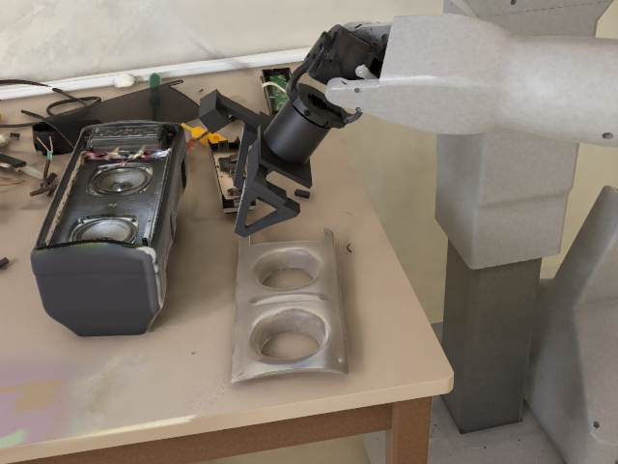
Kindly provide the distance between the black speaker box located at [111, 196] and the white cable trunking strip located at [185, 72].
A: 0.36 m B: 0.61 m

B

So which is further, the white cable trunking strip located at [185, 72] or the dark brown cable located at [45, 176]?
A: the dark brown cable B: the white cable trunking strip

B

How far does the black speaker box located at [111, 196] lie from the point of view of this shot?
A: 1.11 m B: 0.63 m

A

Tell me the distance from the viewpoint to pixel [233, 227].
A: 0.60 m B: 0.29 m C: 0.14 m D: 1.24 m

D

Between pixel [154, 52] and pixel [274, 225], what's closest to the camera?
A: pixel [274, 225] B: pixel [154, 52]

A

Could you check which is nearer to the camera, pixel [200, 222] or pixel [433, 452]?
A: pixel [200, 222] B: pixel [433, 452]

A

I want to know how far the dark brown cable located at [45, 176] is from pixel [200, 222].
A: 2.35 m B: 0.55 m C: 1.14 m D: 0.27 m

D

how far is pixel [274, 225] from pixel [233, 227] in real life
A: 0.22 m B: 0.14 m C: 0.09 m D: 0.06 m

D

